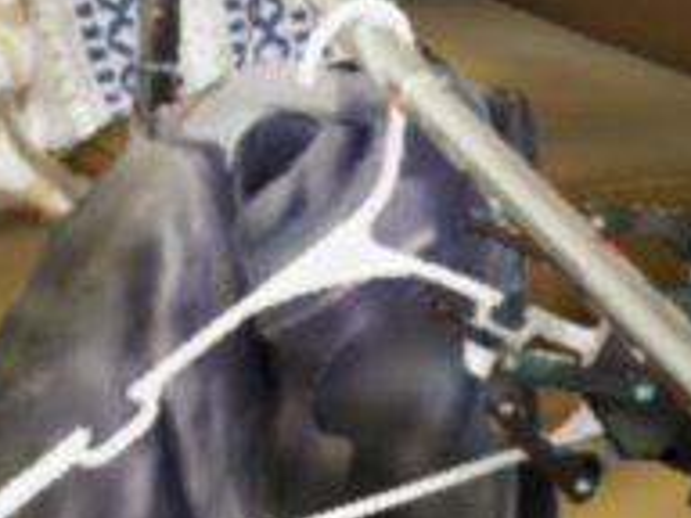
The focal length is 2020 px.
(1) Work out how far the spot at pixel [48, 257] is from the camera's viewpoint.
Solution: About 37.8 inches.
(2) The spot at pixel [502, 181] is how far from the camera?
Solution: About 25.6 inches.
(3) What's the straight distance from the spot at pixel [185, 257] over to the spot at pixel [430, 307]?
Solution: About 5.0 inches.
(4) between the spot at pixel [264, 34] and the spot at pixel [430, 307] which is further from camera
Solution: The spot at pixel [264, 34].
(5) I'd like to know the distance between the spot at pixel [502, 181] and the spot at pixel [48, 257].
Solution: About 14.4 inches.
